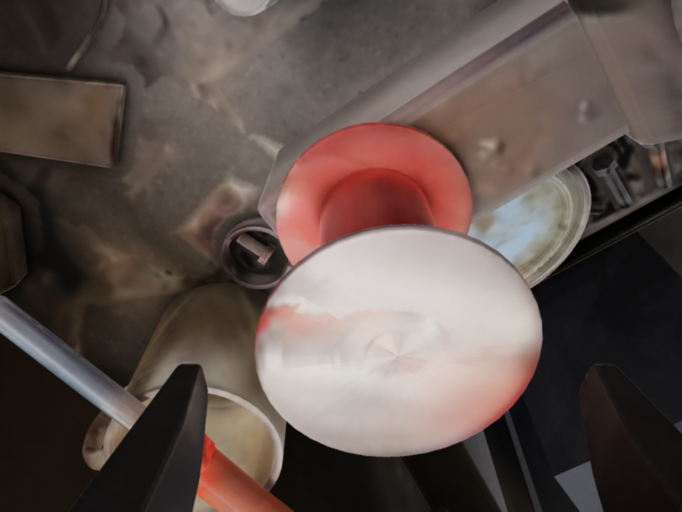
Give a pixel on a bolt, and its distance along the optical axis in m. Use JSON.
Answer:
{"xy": [264, 254], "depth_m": 0.295}

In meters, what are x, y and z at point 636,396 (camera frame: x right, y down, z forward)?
(0.051, 0.024, 0.105)

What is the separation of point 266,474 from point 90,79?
190 millimetres

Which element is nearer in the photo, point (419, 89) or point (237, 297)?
point (419, 89)

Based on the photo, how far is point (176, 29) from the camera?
256mm

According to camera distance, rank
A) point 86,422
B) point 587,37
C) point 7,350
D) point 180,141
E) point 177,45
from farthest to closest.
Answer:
point 86,422, point 7,350, point 180,141, point 177,45, point 587,37

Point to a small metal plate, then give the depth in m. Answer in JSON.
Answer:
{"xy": [66, 107], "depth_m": 0.266}

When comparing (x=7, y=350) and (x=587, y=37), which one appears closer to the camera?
(x=587, y=37)

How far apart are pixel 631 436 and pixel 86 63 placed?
9.97 inches

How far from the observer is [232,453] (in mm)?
305

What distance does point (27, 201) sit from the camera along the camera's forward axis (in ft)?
0.962

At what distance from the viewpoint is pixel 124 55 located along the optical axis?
10.27 inches

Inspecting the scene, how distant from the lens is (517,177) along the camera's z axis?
17.2 cm

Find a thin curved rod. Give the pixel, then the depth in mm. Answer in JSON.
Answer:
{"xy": [86, 41], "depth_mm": 255}

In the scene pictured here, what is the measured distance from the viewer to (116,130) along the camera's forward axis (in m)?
0.271

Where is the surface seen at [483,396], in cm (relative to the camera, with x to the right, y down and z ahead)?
(2.9, 2.9, 12.4)

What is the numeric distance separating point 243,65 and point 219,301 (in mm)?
111

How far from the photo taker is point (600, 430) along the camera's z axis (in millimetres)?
109

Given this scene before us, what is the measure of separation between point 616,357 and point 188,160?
323 millimetres

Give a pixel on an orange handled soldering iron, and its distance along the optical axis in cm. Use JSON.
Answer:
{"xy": [46, 353], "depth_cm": 22.1}

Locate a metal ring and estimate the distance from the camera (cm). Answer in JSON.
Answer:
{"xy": [226, 260], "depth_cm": 29.7}

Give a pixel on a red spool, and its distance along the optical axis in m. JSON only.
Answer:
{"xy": [397, 262], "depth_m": 0.109}

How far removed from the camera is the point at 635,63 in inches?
5.92
